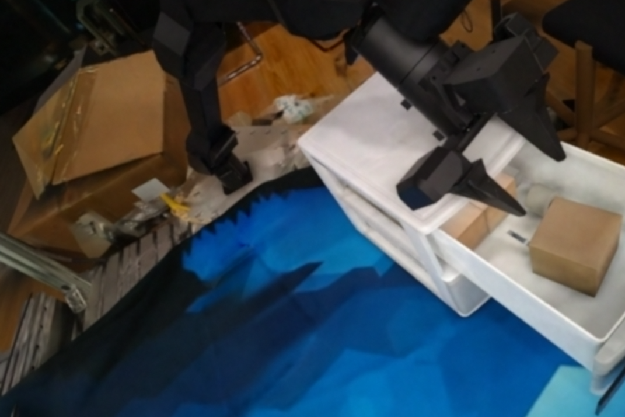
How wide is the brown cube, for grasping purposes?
3.0in

